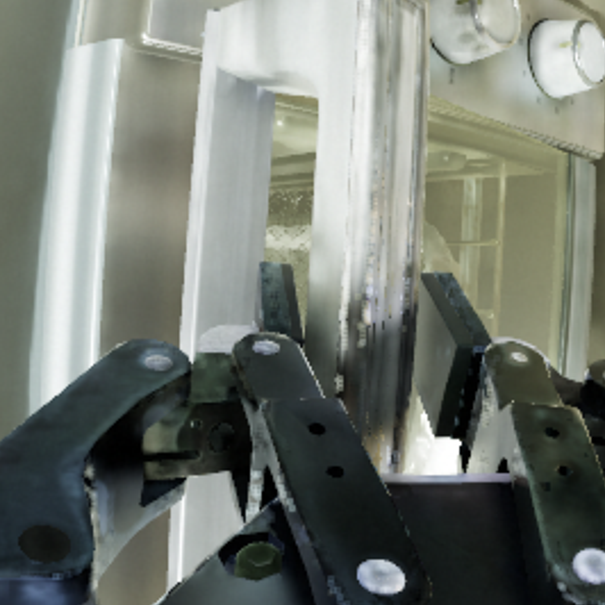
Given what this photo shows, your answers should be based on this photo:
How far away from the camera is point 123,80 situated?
218 millimetres

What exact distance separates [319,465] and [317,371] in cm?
5.7

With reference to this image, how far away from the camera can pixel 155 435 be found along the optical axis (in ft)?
0.393

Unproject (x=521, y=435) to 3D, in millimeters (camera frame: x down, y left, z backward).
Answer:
(19, -31, -101)

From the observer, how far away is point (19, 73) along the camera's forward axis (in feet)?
0.943

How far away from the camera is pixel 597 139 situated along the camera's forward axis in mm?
343

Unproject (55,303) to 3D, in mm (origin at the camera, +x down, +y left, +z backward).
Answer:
(1, 77, -227)

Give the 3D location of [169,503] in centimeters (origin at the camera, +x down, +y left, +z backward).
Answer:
(3.5, 2.3, -12.4)

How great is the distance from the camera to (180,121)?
0.230 meters

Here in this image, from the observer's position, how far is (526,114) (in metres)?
0.310

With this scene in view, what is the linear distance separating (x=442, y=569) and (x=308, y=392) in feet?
0.121

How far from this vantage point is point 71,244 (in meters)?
0.223

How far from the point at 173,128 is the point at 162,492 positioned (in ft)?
0.456

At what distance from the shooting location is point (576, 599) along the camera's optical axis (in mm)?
74

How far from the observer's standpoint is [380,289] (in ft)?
0.478
